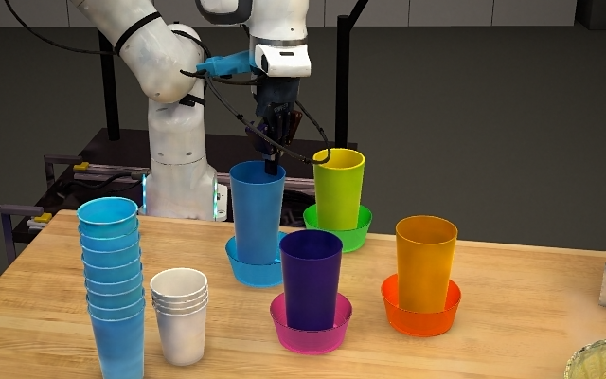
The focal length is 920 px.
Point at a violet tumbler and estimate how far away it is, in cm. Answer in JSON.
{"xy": [313, 279], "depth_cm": 125.5}
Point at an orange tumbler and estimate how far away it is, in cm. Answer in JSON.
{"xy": [425, 252], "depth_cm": 128.8}
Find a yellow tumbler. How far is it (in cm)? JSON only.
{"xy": [342, 155], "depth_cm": 159.0}
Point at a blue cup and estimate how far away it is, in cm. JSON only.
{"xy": [128, 238], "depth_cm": 113.8}
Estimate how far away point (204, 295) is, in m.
1.252
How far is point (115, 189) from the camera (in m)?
2.001
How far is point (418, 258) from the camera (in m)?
1.295
